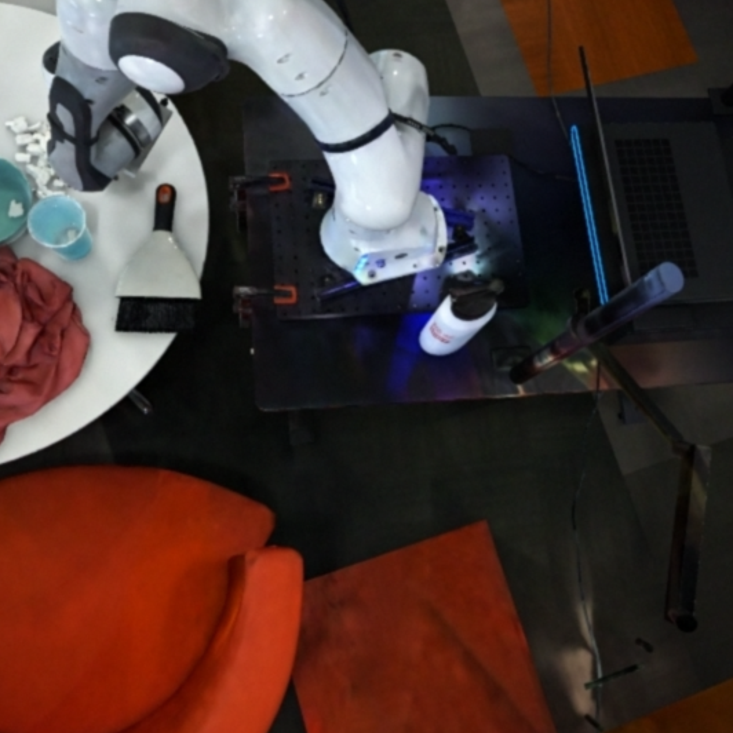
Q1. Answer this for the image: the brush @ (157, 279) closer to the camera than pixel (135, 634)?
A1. Yep.

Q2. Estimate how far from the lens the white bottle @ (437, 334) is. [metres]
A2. Maybe 1.2 m.

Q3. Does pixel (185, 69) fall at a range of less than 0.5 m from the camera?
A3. Nope.

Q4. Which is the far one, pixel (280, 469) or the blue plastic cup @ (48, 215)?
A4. Pixel (280, 469), I'd say.

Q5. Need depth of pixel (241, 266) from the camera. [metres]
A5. Looks like 2.2 m.

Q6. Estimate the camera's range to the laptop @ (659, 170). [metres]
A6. About 1.3 m from the camera.

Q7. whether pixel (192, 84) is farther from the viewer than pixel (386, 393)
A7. Nope.

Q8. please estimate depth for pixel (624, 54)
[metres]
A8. It's about 2.5 m away.

